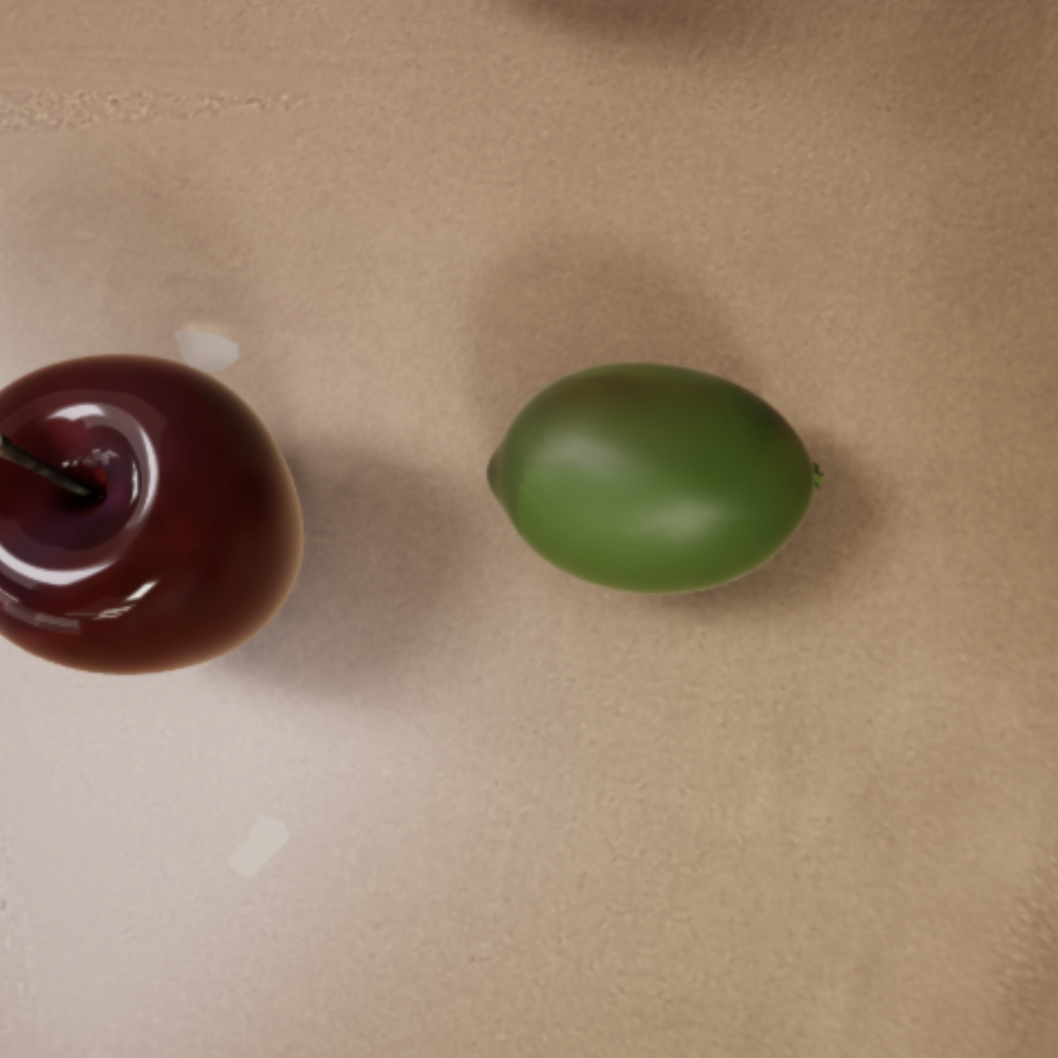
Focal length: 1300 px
the green lime width (real) ... 72 millimetres
the green lime depth from viewpoint ... 301 millimetres
the dark red apple depth (from camera) ... 279 millimetres
